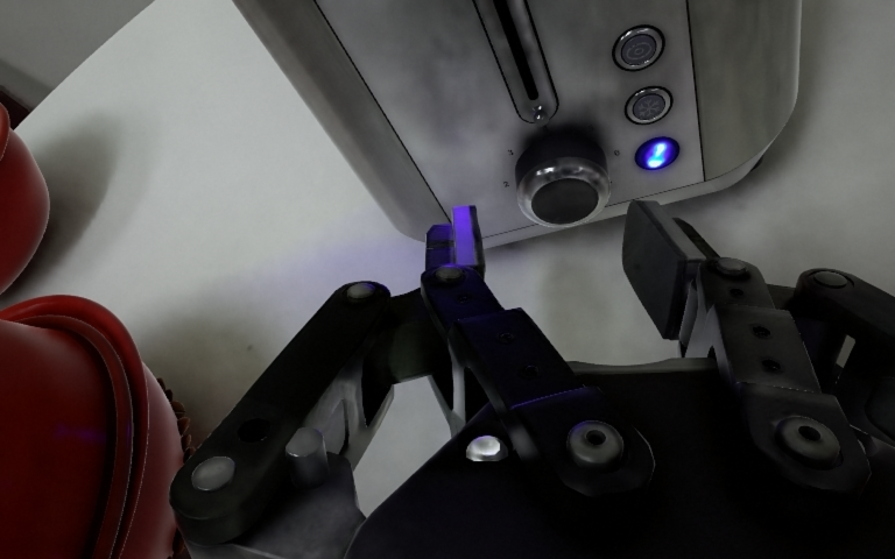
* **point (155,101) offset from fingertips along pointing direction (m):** 0.26
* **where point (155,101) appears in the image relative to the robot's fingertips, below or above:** above
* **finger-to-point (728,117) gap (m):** 0.06
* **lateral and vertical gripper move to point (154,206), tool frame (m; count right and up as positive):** [-0.20, -0.06]
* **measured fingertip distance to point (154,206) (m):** 0.27
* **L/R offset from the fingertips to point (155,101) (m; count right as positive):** -0.22
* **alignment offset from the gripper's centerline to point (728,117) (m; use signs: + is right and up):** [0.05, 0.03]
